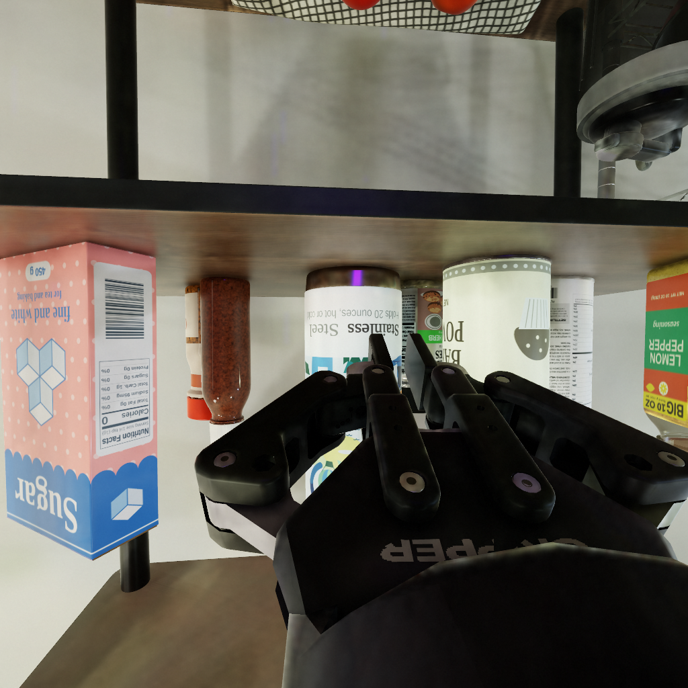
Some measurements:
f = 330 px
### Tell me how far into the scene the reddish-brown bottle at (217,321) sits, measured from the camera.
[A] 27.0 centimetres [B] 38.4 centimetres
A

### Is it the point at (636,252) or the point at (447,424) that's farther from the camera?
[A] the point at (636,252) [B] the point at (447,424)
A

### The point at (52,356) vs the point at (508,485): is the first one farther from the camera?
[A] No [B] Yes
B

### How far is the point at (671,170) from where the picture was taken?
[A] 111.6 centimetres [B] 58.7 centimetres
B

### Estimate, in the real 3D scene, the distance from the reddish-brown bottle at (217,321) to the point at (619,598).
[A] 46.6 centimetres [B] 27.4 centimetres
B

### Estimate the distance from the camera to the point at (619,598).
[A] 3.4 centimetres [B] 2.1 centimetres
A

